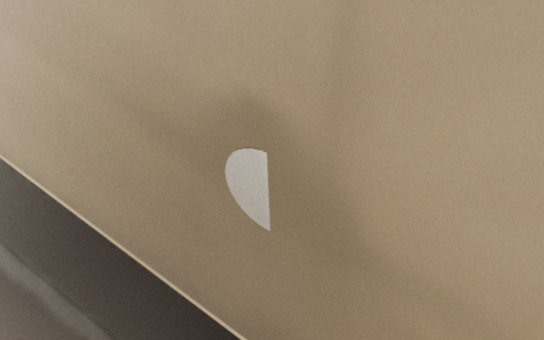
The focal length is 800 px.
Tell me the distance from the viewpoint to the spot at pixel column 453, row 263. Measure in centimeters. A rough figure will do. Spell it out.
fourteen centimetres
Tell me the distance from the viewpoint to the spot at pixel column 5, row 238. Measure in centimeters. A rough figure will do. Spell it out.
twenty-nine centimetres
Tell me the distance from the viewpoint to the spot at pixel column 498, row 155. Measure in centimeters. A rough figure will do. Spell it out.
twelve centimetres
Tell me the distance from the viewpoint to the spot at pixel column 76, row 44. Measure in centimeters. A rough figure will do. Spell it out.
eighteen centimetres
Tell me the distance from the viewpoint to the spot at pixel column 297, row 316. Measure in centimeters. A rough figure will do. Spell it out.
eighteen centimetres
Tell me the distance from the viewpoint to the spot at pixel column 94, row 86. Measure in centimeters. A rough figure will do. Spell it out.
nineteen centimetres
